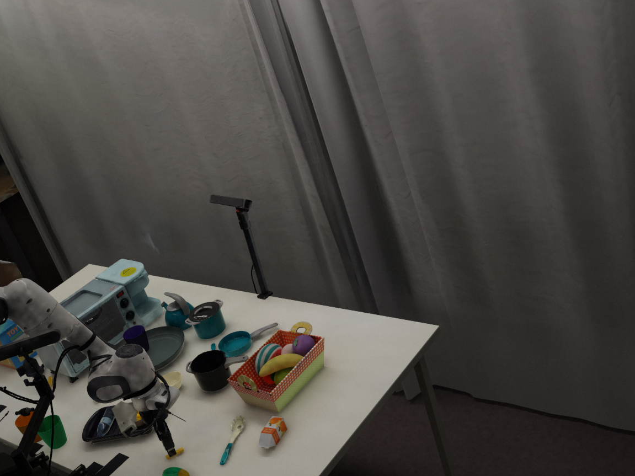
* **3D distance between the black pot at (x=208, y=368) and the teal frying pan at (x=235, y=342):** 0.6 feet
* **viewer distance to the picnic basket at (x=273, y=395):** 7.5 feet
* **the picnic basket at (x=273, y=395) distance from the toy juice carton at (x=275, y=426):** 0.3 feet
